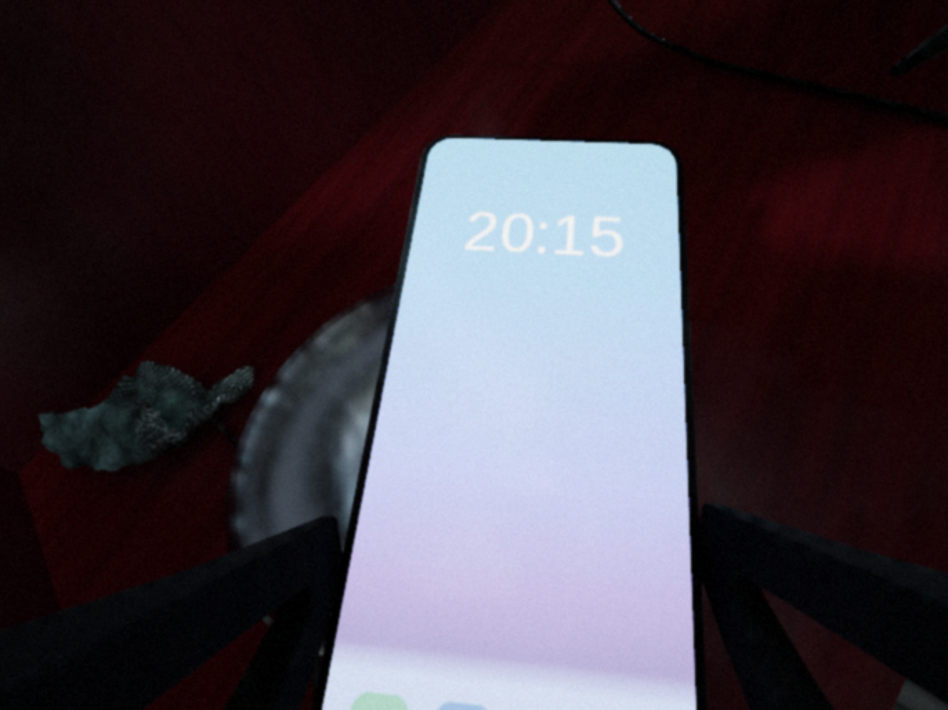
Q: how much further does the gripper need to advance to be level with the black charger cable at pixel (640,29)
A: 373 mm.
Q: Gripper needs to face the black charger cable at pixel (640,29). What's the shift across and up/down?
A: Right by 108 mm and up by 228 mm.
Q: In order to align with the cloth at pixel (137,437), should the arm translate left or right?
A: Left.
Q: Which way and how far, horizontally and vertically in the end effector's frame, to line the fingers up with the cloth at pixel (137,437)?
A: Left by 241 mm and down by 59 mm.
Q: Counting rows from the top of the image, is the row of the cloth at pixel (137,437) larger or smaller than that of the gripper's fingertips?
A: Smaller.
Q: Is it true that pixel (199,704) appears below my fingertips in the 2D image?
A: Yes.
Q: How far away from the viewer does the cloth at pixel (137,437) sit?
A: 285 mm.
